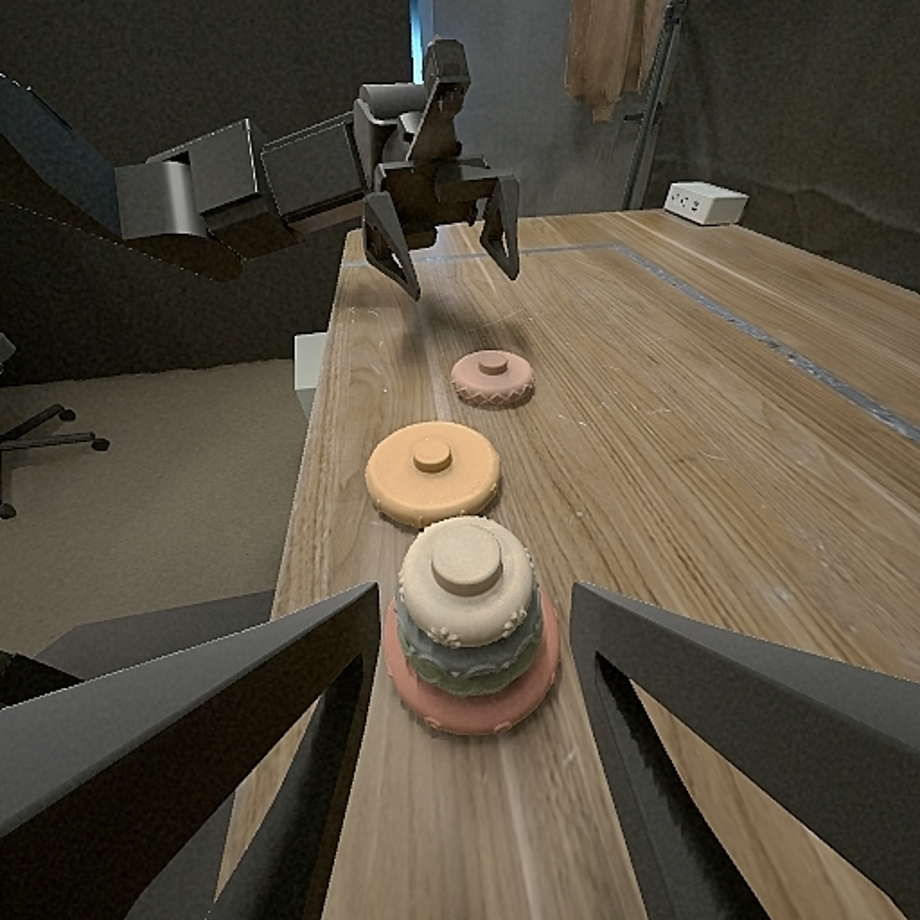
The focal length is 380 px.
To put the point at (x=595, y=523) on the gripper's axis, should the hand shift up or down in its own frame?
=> down
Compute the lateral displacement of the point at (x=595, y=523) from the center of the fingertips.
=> 0.083 metres right
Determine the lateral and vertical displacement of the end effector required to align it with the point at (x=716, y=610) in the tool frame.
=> 0.132 metres right / 0.072 metres down
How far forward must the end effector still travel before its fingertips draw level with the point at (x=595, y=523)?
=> 0.153 metres
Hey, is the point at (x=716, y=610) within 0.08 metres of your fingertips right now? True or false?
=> false
